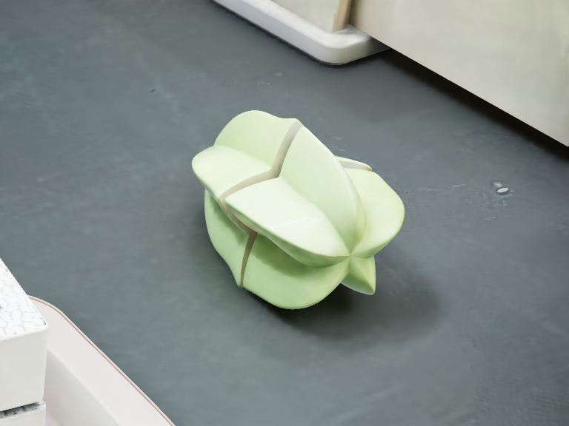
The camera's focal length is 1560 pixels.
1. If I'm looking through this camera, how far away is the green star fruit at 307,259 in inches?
16.3 in.
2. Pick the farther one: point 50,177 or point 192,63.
Point 192,63.
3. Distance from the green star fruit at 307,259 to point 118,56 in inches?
6.6 in.
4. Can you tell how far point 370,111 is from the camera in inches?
21.4 in.
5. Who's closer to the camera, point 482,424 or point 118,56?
Point 482,424.
